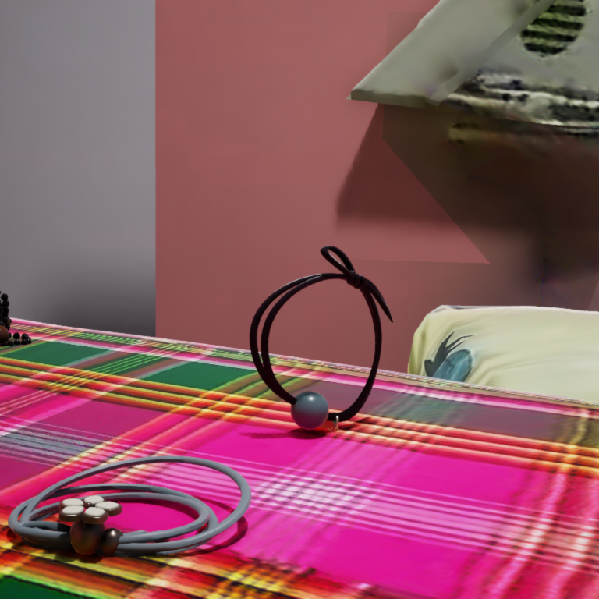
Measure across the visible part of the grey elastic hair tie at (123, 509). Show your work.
Actual size: about 6.2 cm
Endpoints: (7, 522), (251, 495)
Apparent size = sqrt((251 - 7)^2 + (522 - 495)^2) = 245 px
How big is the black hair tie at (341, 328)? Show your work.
Actual size: about 5.2 cm
Endpoints: (273, 391), (380, 293)
Apparent size = sqrt((380 - 273)^2 + (391 - 293)^2) = 145 px
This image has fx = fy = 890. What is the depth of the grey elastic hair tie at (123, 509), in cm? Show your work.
Distance from the camera = focal length * actual size / apparent size = 890 * 6.2 / 245 = 22.5 cm
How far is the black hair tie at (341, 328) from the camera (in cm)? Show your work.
Distance from the camera = focal length * actual size / apparent size = 890 * 5.2 / 145 = 31.9 cm
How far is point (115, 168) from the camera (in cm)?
207.5
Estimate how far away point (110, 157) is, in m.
2.072
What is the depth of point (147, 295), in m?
2.121
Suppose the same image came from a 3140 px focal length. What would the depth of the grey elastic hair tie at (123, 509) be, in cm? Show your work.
Distance from the camera = focal length * actual size / apparent size = 3140 * 6.2 / 245 = 79.5 cm
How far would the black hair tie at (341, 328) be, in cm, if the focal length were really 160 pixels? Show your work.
Distance from the camera = focal length * actual size / apparent size = 160 * 5.2 / 145 = 5.7 cm
